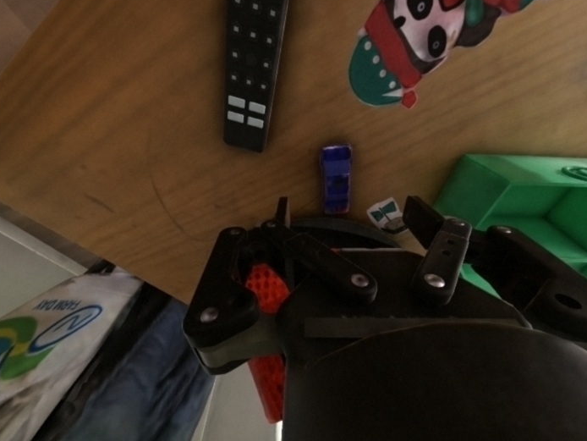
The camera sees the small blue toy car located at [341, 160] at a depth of 7 in.
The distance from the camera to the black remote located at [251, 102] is 6 in.
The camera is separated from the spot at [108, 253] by 11 in.
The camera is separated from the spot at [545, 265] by 3 in.
